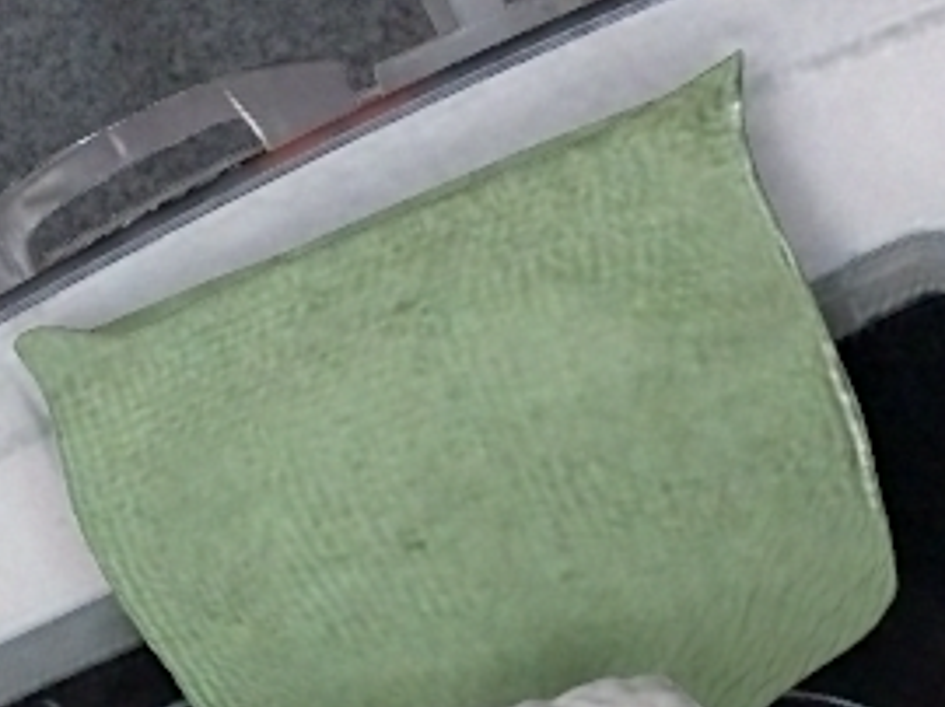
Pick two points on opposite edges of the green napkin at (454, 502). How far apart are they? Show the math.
Real span ≈ 10.4 cm
Edge pixels: (137, 627), (835, 353)
Apparent span = √((835 − 137)² + (627 − 353)²) = 750 px
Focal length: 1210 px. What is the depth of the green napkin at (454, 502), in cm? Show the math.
Distance from the camera = focal length × real span / apparent span = 1210 × 10.4 / 750 = 16.8 cm
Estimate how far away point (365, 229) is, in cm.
15.6
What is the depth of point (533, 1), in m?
0.192
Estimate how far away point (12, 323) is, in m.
0.164
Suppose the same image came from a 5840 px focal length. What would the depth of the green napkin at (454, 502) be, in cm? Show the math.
Distance from the camera = focal length × real span / apparent span = 5840 × 10.4 / 750 = 81.0 cm
